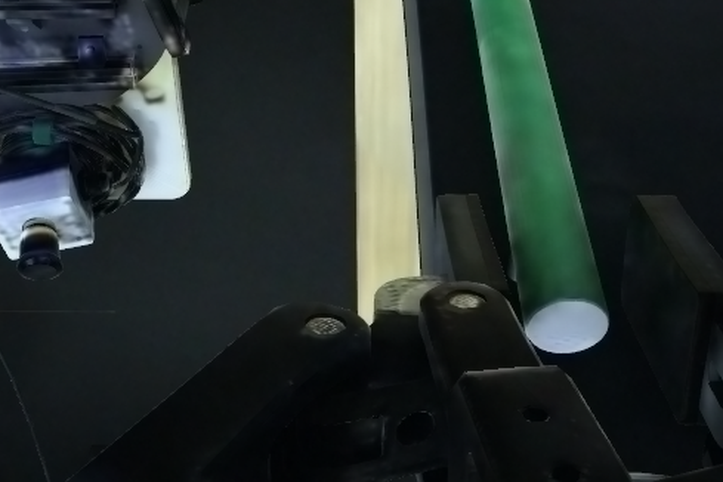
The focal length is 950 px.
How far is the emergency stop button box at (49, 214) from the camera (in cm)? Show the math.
Physical size: about 10.6 cm
Edge pixels: (34, 148), (62, 264)
Apparent size = sqrt((62 - 34)^2 + (264 - 148)^2) = 119 px
Depth = focal length * physical size / apparent size = 950 * 10.6 / 119 = 84.6 cm
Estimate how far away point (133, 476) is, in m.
0.09
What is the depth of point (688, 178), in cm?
22.1
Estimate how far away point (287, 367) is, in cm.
11.0
